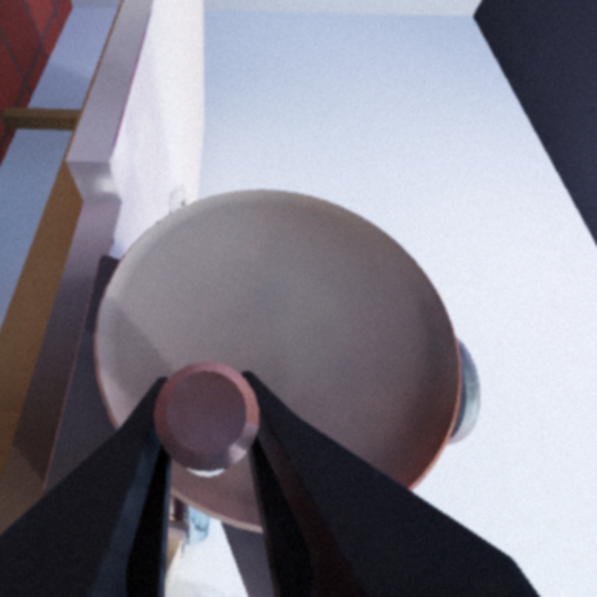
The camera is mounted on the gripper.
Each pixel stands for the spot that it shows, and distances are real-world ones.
Give an estimate of the distance between the point at [122, 537] and the point at [148, 357]. Answer: 104 millimetres.
In this image, which is closer: the point at [162, 500] or the point at [73, 117]? Answer: The point at [162, 500].
What's the camera depth reading for the point at [220, 368]? Answer: 78 millimetres.
Looking at this photo, what's the depth of the point at [148, 357]? Answer: 142 millimetres.
Depth of the point at [122, 537] from the viewer? Answer: 47 millimetres.
Range to the point at [376, 397]? Answer: 162 millimetres.
The point at [191, 459] is how far from the camera? Answer: 68 millimetres.
What is the distance between the point at [220, 368] and the point at [73, 117], measured point to point? Answer: 1387 millimetres.
